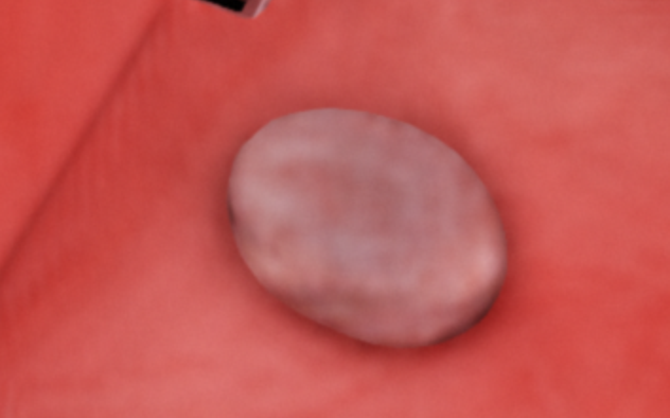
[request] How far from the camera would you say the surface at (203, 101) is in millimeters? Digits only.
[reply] 313
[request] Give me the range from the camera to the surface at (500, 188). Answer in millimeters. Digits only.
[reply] 307
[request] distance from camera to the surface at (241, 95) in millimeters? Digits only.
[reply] 314
